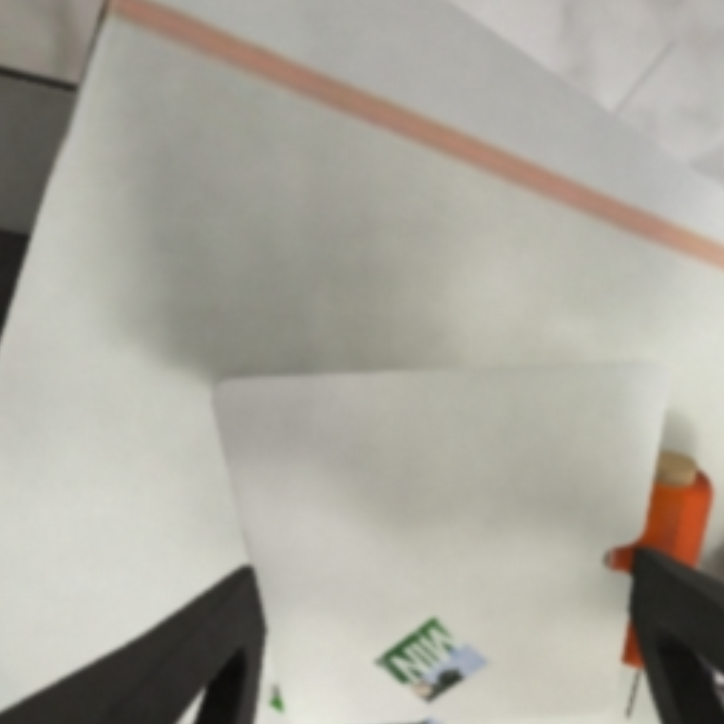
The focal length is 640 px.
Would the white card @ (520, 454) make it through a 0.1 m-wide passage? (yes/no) Yes
